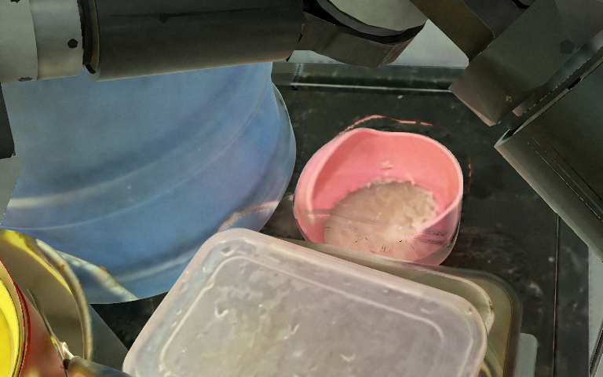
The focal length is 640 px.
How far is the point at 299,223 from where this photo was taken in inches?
18.86

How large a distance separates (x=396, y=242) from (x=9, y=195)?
34.8 centimetres

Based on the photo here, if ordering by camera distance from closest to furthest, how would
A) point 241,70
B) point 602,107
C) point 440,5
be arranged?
1. point 602,107
2. point 440,5
3. point 241,70

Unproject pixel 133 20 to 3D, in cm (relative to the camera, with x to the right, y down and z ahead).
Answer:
(-6.0, -6.0, 22.8)

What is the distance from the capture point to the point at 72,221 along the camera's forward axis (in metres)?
0.425

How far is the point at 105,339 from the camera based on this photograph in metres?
0.414

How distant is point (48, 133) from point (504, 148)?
10.33 inches

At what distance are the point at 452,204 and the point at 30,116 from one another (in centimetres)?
31.3

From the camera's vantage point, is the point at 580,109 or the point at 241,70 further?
the point at 241,70

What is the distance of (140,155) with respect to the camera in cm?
41.2

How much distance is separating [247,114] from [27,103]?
15.3cm

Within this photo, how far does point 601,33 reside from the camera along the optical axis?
8.98 inches

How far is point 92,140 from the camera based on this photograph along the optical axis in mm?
390

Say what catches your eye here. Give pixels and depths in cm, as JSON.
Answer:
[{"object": "pink bowl", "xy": [400, 163], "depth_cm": 53.4}]

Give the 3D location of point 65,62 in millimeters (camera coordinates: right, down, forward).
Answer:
(-84, -45, 228)

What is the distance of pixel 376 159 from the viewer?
0.533 metres

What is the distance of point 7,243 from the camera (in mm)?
442

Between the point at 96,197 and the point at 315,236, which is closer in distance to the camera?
the point at 96,197
